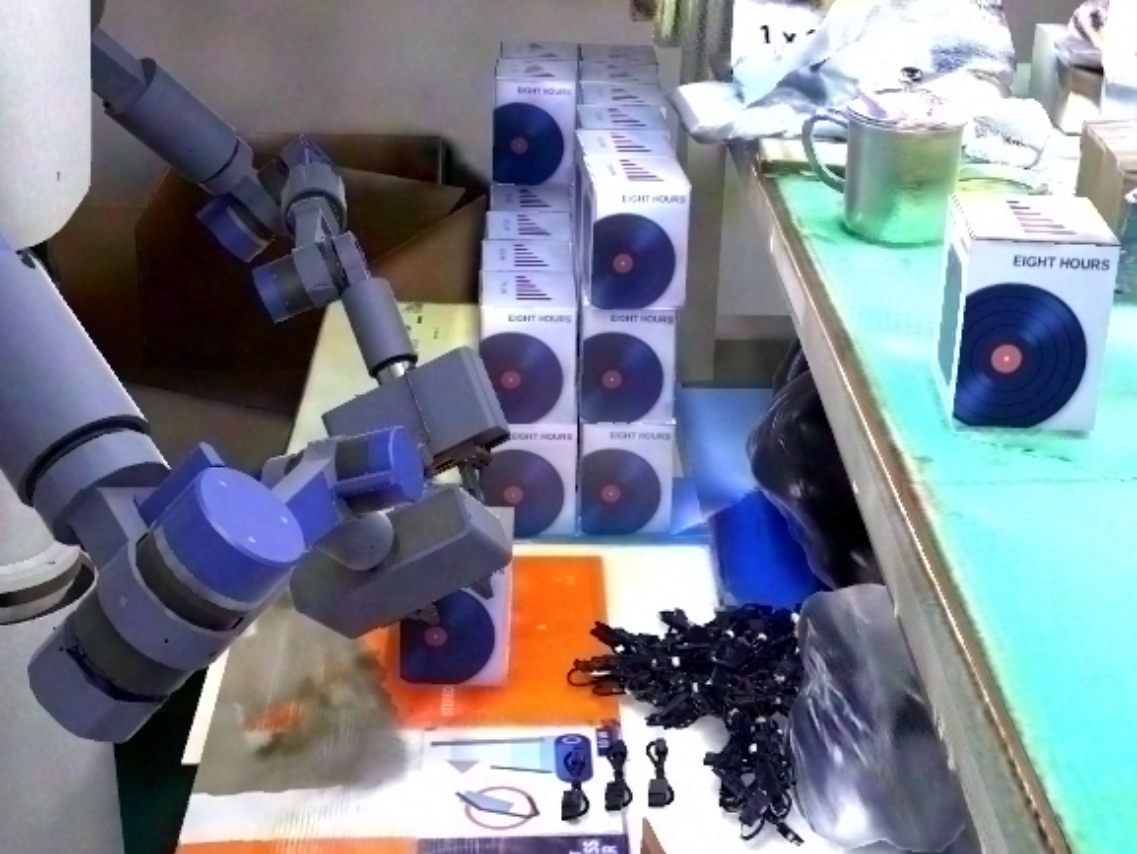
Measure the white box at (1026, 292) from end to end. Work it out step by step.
Real span ≈ 15.1 cm
Opposite edges: (1012, 427), (1037, 195)
Span in the image = √((1037 − 1012)² + (427 − 195)²) = 233 px
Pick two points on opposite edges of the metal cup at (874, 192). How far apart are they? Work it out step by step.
Real span ≈ 9.0 cm
Opposite edges: (868, 236), (883, 128)
Span in the image = √((883 − 868)² + (236 − 128)²) = 109 px
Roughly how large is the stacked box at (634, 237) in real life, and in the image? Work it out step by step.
Real span ≈ 15.2 cm
Opposite edges: (632, 309), (637, 156)
Span in the image = √((637 − 632)² + (309 − 156)²) = 153 px
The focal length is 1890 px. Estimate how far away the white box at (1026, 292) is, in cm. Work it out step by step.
Distance = focal length × real span ÷ span in the image = 1890 × 15.1 ÷ 233 = 122.5 cm
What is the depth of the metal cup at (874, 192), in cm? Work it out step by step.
Distance = focal length × real span ÷ span in the image = 1890 × 9.0 ÷ 109 = 156.1 cm
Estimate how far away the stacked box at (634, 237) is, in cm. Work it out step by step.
Distance = focal length × real span ÷ span in the image = 1890 × 15.2 ÷ 153 = 187.8 cm
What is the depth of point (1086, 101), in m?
1.856
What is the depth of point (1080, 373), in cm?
116.1
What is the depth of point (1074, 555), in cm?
102.5
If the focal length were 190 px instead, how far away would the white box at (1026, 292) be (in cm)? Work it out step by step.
Distance = focal length × real span ÷ span in the image = 190 × 15.1 ÷ 233 = 12.3 cm
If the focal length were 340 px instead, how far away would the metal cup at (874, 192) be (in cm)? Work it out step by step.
Distance = focal length × real span ÷ span in the image = 340 × 9.0 ÷ 109 = 28.1 cm
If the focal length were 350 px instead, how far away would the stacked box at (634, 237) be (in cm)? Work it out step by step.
Distance = focal length × real span ÷ span in the image = 350 × 15.2 ÷ 153 = 34.8 cm
